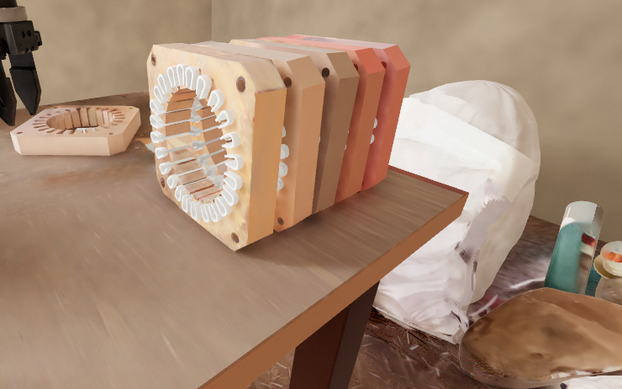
Input: What depth would a depth sensor at the camera report for the point at x=218, y=161 in m? Tell me briefly.
Output: Maybe 0.307 metres.
Input: How far off is the teal white cylinder at pixel x=574, y=248 from the empty stator core at pixel x=118, y=131 in m? Tell me briefly.
Output: Close to 1.574 metres.
Input: I'd like the distance from the camera to the teal white cylinder at pixel x=574, y=248. Give it in m. Tell me briefly.
Output: Its depth is about 1.490 metres.
Input: How far is the point at x=466, y=205 to the point at x=167, y=93 in m? Tell me briefly.
Output: Close to 1.095 metres.
Input: How far does the point at x=397, y=309 lie from the point of view of this shot in m? Tell me briefly.
Output: 1.342 metres.
